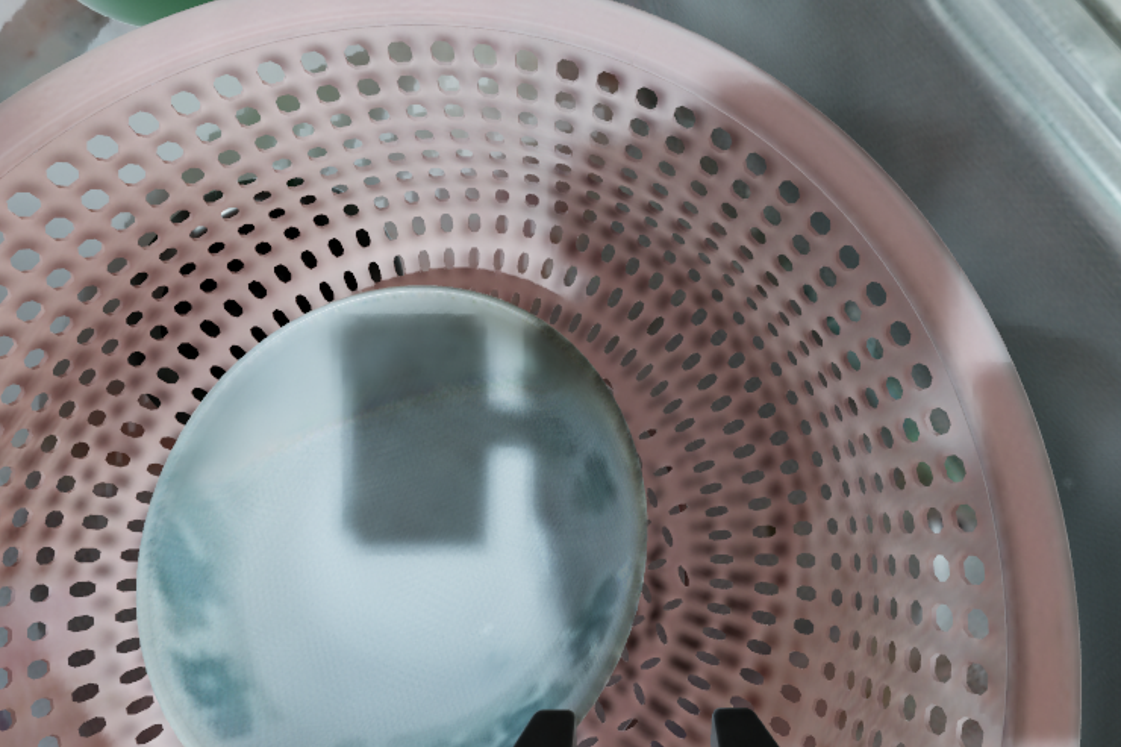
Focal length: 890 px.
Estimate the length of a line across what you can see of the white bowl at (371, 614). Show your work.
True size: about 13.1 cm
Opposite edges: (139, 556), (646, 556)
Size in pixels = 646 - 139 = 507 px
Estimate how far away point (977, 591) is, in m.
0.191
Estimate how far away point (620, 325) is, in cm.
29.5
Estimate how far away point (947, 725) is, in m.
0.190
